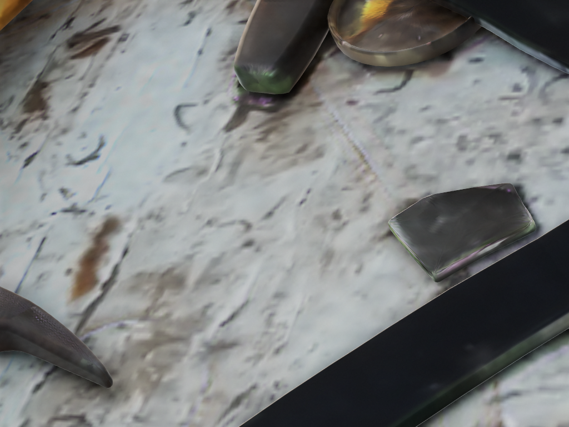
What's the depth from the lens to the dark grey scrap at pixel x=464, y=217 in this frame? about 539 mm
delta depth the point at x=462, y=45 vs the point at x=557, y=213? about 80 mm
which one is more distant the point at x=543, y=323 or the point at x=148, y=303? the point at x=148, y=303
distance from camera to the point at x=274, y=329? about 538 mm
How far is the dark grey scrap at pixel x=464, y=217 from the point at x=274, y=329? about 76 mm
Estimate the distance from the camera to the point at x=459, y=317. about 505 mm
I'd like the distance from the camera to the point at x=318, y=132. about 605 mm
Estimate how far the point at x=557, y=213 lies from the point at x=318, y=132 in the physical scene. about 113 mm
